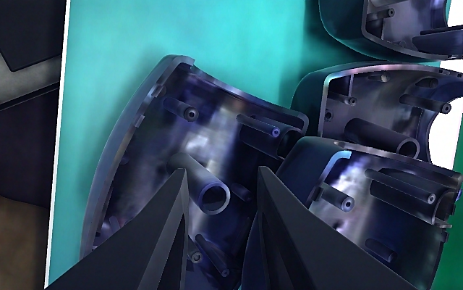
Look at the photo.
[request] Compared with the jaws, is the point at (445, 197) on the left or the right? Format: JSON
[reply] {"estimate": "right"}
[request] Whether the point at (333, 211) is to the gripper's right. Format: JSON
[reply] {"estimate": true}
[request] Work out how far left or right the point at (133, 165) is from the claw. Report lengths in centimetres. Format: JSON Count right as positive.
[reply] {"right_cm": -5.4}
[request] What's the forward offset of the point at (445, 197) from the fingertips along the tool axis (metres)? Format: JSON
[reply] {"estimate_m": 0.044}
